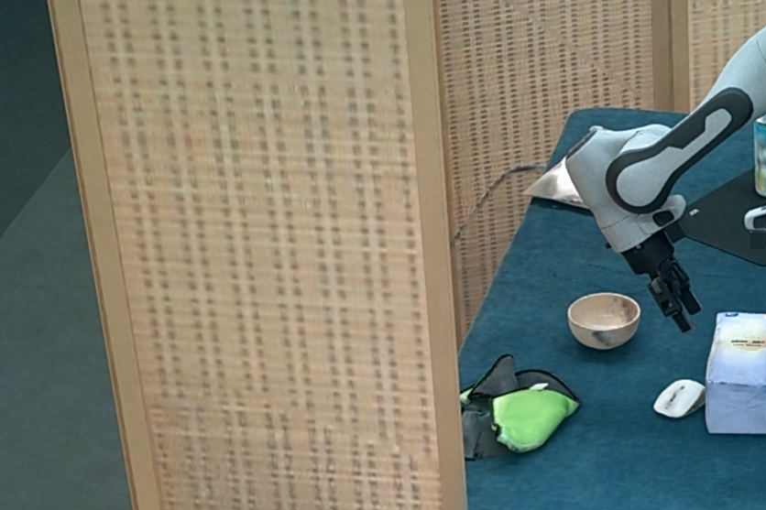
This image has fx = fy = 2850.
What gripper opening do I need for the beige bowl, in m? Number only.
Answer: 0.11
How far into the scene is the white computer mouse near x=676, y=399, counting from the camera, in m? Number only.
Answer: 4.49
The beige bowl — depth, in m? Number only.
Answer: 4.72
